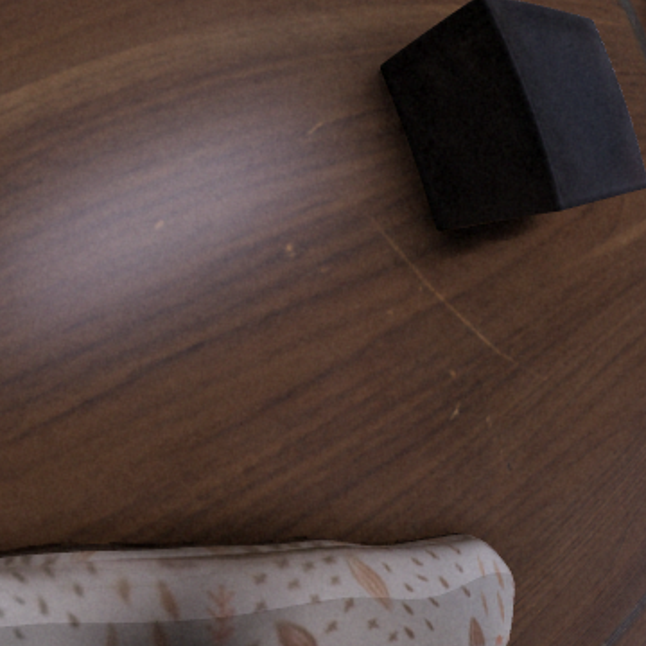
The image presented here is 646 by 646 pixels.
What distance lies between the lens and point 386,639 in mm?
98

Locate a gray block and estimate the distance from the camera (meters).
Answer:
[494, 149], 0.113 meters

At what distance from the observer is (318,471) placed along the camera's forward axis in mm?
129

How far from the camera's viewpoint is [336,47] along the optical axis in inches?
5.12

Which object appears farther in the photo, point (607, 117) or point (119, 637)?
point (607, 117)

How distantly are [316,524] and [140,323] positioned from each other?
74 mm

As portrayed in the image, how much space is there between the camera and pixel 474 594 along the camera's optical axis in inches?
4.82

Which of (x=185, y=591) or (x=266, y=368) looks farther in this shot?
(x=266, y=368)

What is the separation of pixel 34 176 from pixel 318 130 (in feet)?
0.245

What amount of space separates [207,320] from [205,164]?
0.129 feet

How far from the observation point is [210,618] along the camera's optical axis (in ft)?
0.282

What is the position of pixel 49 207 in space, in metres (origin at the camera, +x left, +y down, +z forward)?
(0.062, -0.029, 0.097)

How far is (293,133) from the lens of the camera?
0.124 meters

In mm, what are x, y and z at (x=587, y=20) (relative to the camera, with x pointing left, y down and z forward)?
(-84, -93, 114)

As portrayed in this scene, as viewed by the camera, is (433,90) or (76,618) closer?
(76,618)

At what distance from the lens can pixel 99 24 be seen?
0.100 m

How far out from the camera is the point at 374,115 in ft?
0.444

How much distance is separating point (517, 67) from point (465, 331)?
8.2 cm
